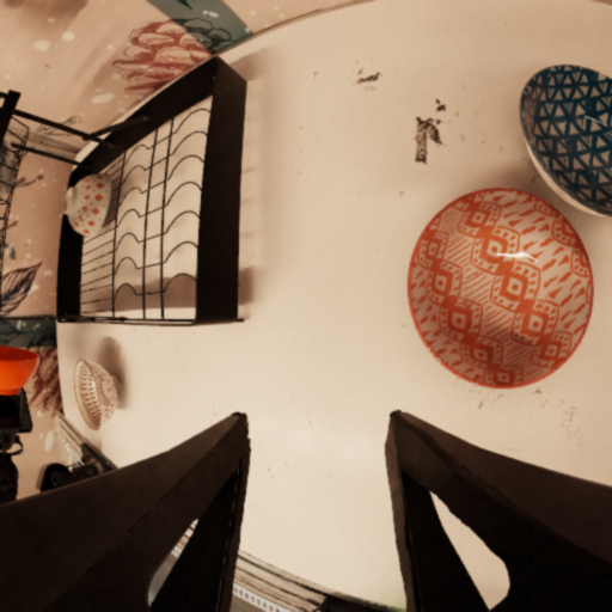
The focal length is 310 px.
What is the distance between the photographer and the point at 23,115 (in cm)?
22.4

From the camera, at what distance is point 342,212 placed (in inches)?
9.98

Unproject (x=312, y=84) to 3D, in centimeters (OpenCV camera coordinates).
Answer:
(0.7, -23.4, 26.6)

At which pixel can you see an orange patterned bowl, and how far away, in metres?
(512,310), 0.182 metres

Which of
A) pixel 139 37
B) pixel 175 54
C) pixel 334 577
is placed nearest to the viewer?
pixel 334 577

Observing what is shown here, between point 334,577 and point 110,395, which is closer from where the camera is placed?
point 334,577

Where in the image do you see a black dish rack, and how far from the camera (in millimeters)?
(216, 300), 248 millimeters

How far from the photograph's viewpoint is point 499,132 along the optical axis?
18.8 cm

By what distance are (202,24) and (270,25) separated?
4.14 inches

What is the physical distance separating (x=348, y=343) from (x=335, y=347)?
0.012m

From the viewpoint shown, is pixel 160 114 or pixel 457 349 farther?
pixel 160 114

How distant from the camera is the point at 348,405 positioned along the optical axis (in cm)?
25.1

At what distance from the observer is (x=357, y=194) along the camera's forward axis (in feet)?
0.810

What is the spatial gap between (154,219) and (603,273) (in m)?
0.497

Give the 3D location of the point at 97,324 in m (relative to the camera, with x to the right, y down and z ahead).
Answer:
(-0.377, 0.034, 0.468)

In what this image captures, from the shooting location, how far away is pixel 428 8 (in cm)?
20.0

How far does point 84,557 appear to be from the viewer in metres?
0.016

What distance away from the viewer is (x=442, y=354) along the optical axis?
6.58 inches

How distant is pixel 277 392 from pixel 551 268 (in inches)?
9.91
